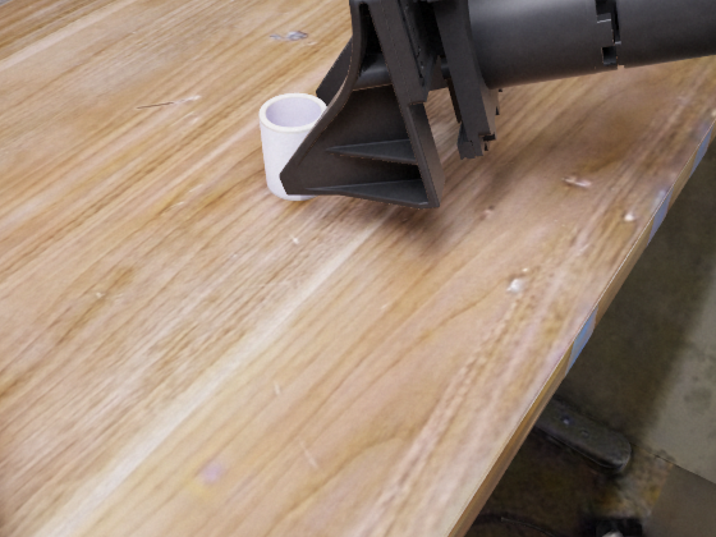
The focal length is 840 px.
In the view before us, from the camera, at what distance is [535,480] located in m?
1.300

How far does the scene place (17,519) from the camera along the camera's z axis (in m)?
0.300

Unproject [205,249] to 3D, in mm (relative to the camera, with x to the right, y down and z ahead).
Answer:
(-73, -9, 399)

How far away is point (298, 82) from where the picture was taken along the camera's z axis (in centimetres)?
50.7

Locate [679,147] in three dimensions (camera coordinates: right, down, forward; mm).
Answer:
(175, -66, 451)

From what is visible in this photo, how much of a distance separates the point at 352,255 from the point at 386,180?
1.67 inches

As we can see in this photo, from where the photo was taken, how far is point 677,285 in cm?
110.5

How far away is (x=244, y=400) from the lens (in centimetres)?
33.5

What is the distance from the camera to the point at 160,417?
13.00 inches

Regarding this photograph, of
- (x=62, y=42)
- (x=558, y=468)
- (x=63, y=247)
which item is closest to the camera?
(x=63, y=247)

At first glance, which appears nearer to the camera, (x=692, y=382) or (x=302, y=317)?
(x=302, y=317)

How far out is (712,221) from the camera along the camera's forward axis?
1019 millimetres

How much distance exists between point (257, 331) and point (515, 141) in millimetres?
189

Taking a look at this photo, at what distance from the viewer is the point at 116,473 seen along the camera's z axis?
0.312m

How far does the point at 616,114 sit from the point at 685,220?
2.041 ft

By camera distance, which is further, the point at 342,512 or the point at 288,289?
the point at 288,289

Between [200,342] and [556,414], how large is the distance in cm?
107.6

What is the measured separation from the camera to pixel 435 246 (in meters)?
0.398

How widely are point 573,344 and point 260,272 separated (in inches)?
5.65

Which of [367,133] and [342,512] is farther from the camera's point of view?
[367,133]

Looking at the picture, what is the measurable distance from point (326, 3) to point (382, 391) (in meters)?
0.343

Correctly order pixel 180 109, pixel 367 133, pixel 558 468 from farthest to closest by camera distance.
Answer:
pixel 558 468 > pixel 180 109 > pixel 367 133

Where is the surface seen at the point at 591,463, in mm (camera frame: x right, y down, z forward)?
(357, 298, 1290)
